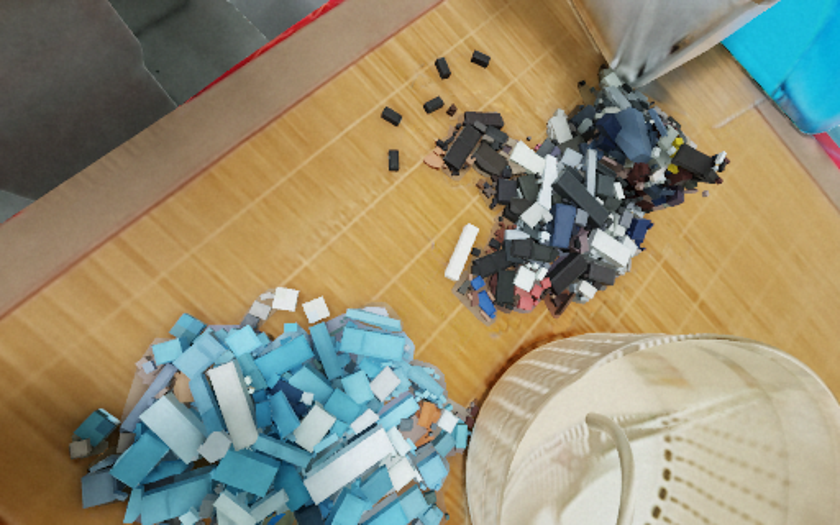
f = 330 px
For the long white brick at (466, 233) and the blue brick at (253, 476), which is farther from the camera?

the long white brick

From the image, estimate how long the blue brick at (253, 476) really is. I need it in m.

0.032 metres

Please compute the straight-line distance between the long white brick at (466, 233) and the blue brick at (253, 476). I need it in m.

0.223 metres

